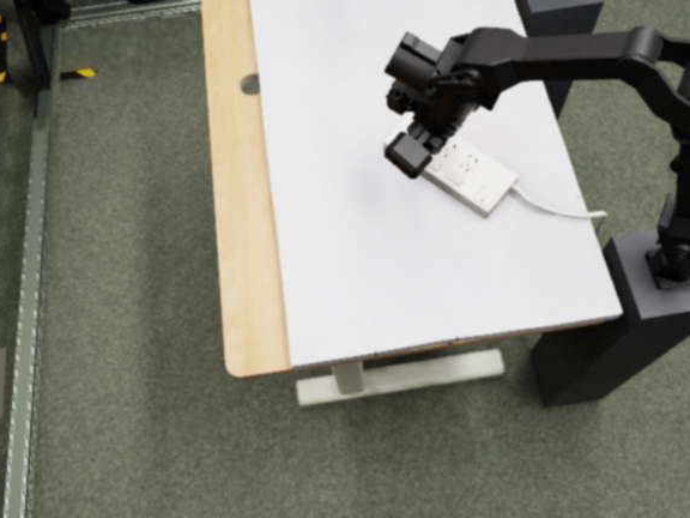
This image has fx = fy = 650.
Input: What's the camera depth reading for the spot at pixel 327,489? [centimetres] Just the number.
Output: 151
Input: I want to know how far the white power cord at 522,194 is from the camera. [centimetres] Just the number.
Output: 104
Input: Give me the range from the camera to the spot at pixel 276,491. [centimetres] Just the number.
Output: 152
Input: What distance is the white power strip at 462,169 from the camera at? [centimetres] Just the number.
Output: 106
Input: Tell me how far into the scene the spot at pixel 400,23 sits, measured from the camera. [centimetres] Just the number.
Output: 123
